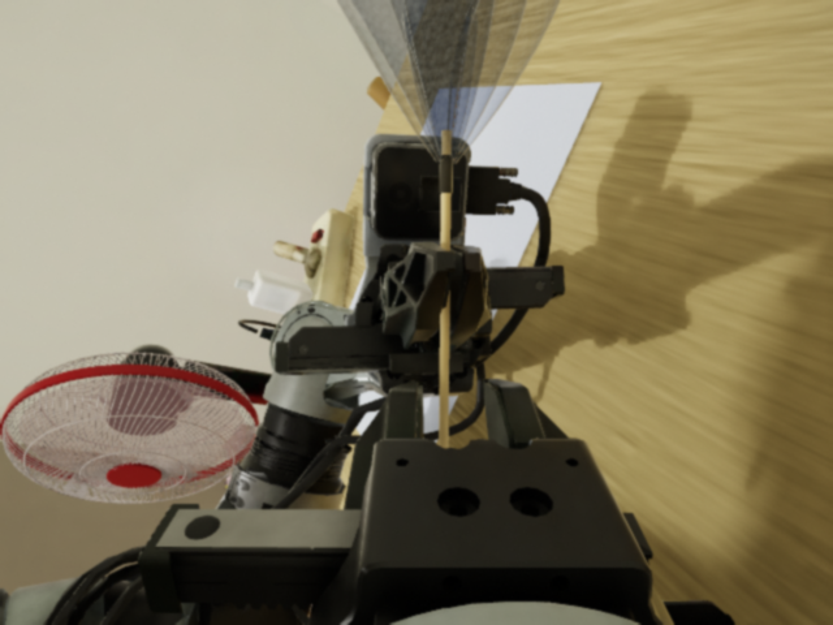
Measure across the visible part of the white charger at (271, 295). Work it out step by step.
Actual span ≈ 3.7 cm
Endpoints: (267, 309), (277, 275)
Apparent span = √((277 - 267)² + (309 - 275)²) = 35 px
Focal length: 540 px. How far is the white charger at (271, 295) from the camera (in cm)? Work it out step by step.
Distance = focal length × actual span / apparent span = 540 × 3.7 / 35 = 57.1 cm
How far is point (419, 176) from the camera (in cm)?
23.8
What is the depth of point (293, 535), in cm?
8.6
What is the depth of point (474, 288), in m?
0.15
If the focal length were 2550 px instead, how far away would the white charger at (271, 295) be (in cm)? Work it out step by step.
Distance = focal length × actual span / apparent span = 2550 × 3.7 / 35 = 269.6 cm
